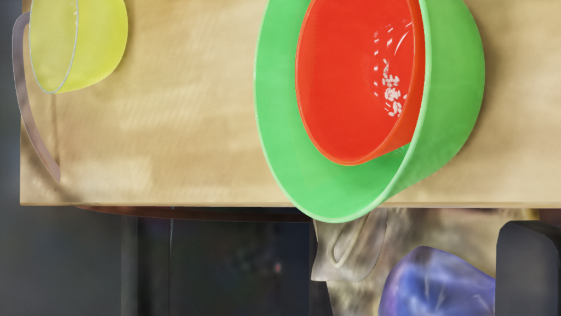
How much distance separates the camera from the spot at pixel x=434, y=67?
Answer:
Around 495 millimetres
How much distance separates the camera from the spot at pixel x=425, y=140?
Answer:
Around 509 millimetres
How much distance separates the camera from the spot at pixel x=355, y=80?
Answer:
Around 614 millimetres
